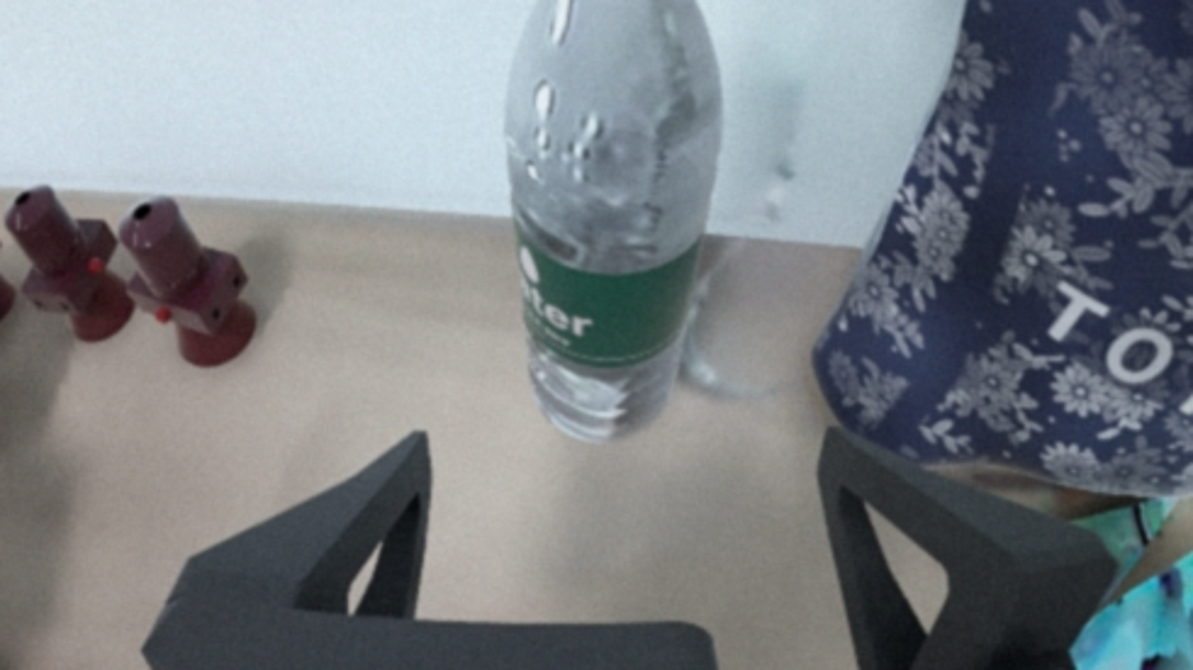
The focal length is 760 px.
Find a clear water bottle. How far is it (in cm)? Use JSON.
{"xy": [605, 286], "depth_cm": 21.9}
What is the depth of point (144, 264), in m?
0.283
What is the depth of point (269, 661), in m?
0.078
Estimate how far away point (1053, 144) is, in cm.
16.7
